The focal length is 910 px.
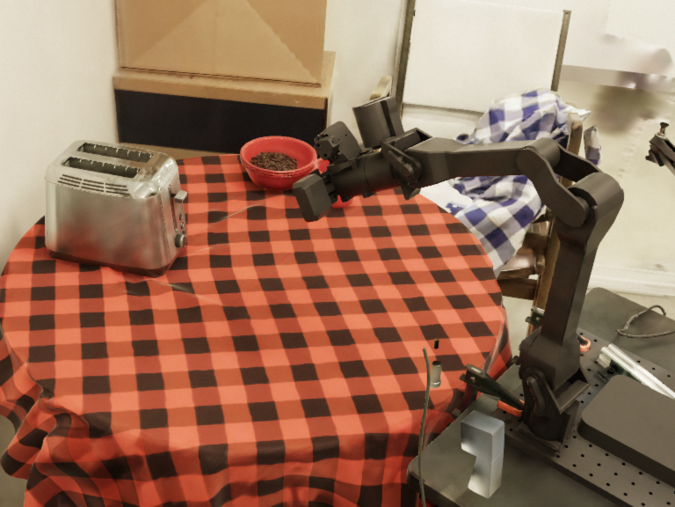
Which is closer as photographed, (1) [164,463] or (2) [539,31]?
(1) [164,463]

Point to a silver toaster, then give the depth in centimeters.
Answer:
(129, 225), 158.0 centimeters

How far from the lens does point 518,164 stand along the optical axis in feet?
3.706

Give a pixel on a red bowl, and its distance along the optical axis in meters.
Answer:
(274, 180), 1.887 meters

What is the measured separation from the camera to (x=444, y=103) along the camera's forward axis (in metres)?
2.589

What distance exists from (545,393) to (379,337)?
0.391 meters

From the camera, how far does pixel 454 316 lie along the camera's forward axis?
161.0 centimetres

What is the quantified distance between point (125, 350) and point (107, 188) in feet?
0.928

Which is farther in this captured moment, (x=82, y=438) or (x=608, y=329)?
(x=608, y=329)

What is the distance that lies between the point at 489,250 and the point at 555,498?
3.512 ft

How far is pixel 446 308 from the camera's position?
1.628m

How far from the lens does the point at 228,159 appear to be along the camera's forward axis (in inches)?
80.04

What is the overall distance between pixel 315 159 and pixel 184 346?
0.589 metres

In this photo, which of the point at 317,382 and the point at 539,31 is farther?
the point at 539,31

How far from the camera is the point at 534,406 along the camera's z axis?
1236 millimetres

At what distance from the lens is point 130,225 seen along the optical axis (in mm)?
1580

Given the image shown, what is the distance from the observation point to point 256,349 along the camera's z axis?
1.499 m

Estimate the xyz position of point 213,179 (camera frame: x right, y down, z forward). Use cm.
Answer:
(-26.8, -16.0, 195.6)

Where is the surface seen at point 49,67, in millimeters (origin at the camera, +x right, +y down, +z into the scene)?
(-613, -396, 1935)
